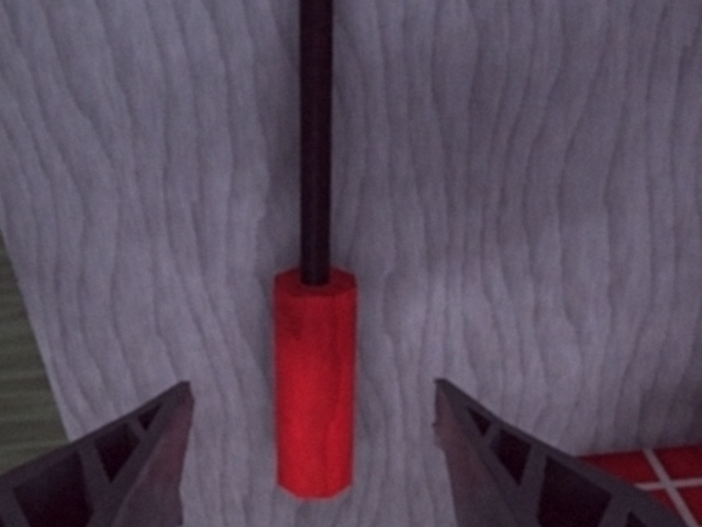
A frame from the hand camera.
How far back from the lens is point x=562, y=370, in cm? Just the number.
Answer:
15.0
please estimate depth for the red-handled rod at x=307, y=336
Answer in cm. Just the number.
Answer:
12.8
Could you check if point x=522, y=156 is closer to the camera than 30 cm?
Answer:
Yes.
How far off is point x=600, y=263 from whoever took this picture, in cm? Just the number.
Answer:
14.0
